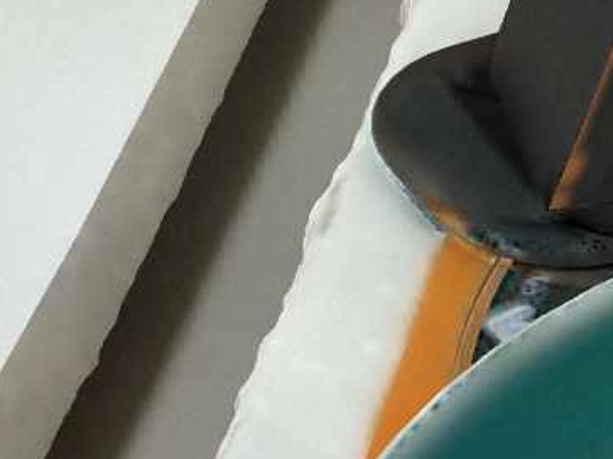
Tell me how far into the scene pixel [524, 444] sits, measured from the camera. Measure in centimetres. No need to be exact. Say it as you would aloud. Thirty centimetres
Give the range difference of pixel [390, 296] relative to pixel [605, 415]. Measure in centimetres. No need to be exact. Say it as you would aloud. Fourteen centimetres
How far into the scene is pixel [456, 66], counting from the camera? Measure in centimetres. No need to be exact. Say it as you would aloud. Forty-eight centimetres
